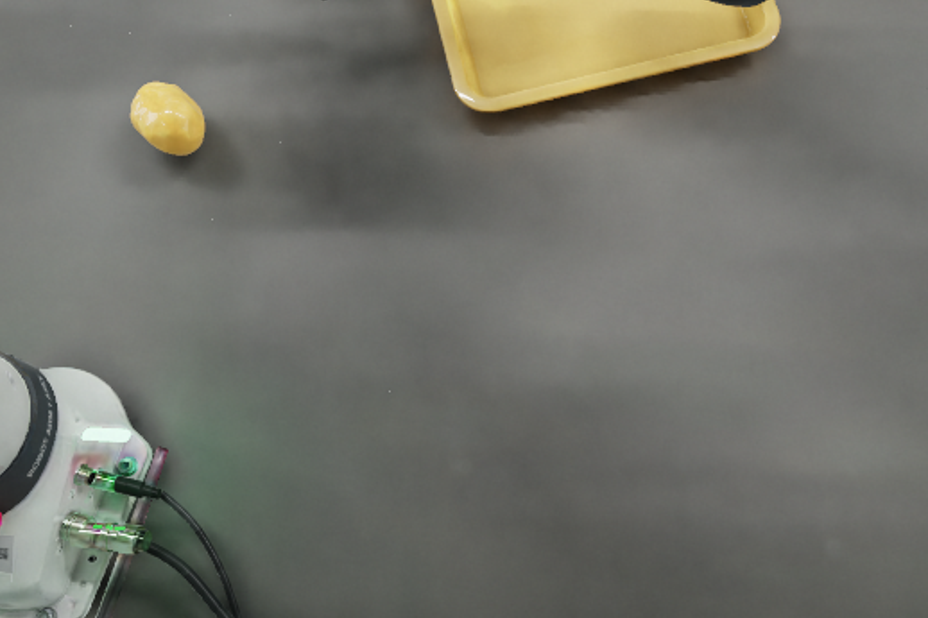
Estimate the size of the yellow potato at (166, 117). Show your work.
True size ≈ 8.1 cm
Opposite edges: (138, 89), (197, 148)
Size in pixels = √((197 - 138)² + (148 - 89)²) = 83 px
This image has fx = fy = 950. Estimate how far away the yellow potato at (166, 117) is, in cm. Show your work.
Depth = focal length · true size / size in pixels = 950 · 8.1 / 83 = 92.7 cm
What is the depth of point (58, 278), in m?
0.927
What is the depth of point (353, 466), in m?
0.852
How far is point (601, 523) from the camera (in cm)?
82.5
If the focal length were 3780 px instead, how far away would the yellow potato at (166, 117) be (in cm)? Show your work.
Depth = focal length · true size / size in pixels = 3780 · 8.1 / 83 = 368.9 cm
